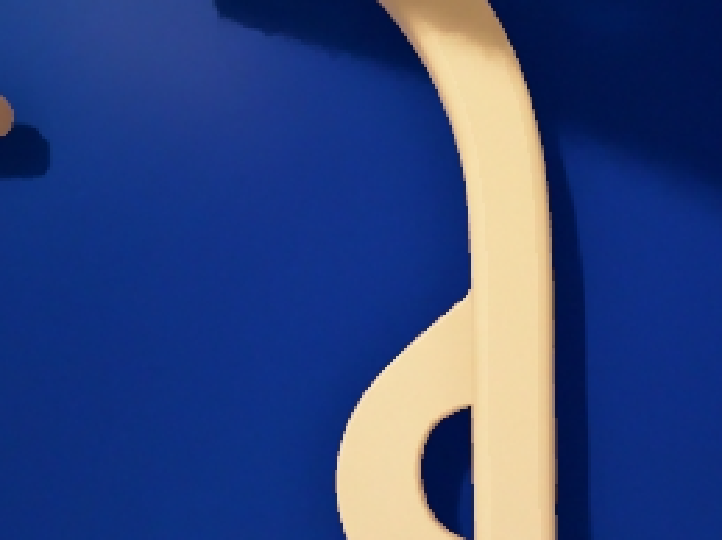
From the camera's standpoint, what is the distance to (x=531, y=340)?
10.7cm

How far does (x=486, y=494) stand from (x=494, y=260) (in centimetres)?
3.0

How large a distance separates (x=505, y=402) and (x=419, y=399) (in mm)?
12

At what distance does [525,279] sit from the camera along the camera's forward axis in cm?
10.9

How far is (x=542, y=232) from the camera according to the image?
0.110m

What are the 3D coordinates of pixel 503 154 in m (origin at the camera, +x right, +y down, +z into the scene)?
(0.019, -0.015, 0.113)

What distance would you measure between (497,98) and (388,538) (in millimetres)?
59

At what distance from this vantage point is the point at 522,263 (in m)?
0.110

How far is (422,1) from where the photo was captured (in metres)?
0.118

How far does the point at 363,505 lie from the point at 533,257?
0.039m

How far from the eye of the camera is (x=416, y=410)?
0.111 meters

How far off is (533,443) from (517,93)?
1.83 inches

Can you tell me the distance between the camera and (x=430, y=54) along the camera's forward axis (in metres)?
0.118

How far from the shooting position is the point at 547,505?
0.104 meters

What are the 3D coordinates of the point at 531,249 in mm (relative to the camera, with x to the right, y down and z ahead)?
(23, -3, 110)

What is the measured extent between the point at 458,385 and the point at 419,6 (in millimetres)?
51

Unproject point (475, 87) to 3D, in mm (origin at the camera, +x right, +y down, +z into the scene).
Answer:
(16, -24, 115)

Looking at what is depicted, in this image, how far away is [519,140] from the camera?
113 mm
